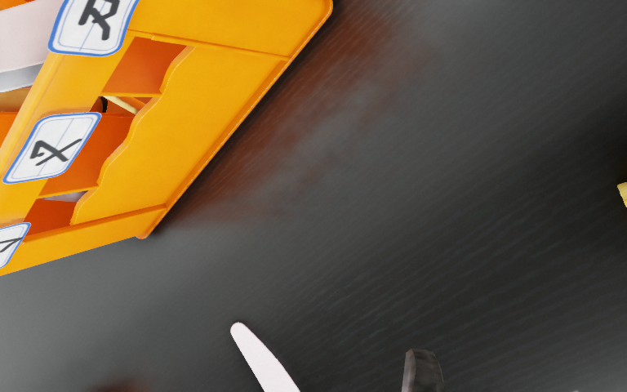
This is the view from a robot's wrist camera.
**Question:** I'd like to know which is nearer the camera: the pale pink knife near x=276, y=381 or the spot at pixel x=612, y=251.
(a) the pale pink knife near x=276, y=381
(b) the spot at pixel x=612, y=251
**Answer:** b

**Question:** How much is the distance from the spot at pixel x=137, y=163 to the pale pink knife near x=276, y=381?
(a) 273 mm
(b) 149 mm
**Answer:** b

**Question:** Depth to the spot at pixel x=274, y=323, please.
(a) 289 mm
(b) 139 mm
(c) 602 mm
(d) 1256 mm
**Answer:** a

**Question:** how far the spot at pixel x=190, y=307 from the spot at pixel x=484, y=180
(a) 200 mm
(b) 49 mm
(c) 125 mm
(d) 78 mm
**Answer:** a

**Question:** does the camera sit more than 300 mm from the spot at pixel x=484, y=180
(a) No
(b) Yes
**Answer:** a

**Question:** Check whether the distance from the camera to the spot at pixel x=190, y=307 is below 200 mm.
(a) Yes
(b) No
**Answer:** b

